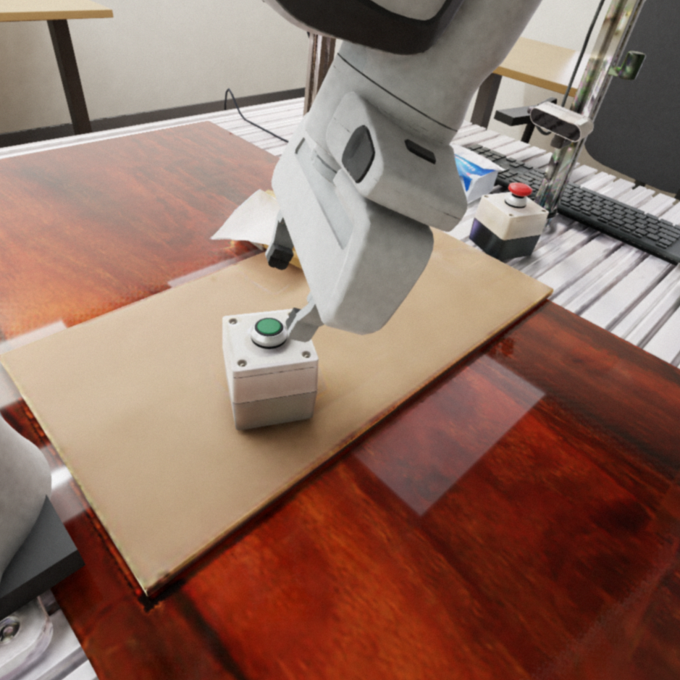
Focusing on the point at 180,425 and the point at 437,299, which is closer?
the point at 180,425

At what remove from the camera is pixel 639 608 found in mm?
360

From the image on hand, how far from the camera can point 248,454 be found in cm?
41.2

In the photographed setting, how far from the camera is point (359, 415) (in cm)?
45.5

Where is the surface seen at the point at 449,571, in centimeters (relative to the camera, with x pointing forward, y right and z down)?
(36.6, 8.1, 17.1)

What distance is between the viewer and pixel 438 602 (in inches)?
13.75

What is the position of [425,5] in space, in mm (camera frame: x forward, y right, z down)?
(219, 38, -150)

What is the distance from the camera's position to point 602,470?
1.475ft

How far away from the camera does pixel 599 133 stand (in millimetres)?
1587

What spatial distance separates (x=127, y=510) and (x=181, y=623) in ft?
0.296

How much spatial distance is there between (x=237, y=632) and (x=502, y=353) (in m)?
0.386

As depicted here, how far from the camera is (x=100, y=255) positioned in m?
0.622

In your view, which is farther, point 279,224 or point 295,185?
point 279,224

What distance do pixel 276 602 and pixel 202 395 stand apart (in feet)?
0.633

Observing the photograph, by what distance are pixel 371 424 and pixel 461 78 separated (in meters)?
0.289

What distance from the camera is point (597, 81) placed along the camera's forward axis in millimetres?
653

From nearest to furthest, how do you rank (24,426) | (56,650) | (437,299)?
(56,650) → (24,426) → (437,299)
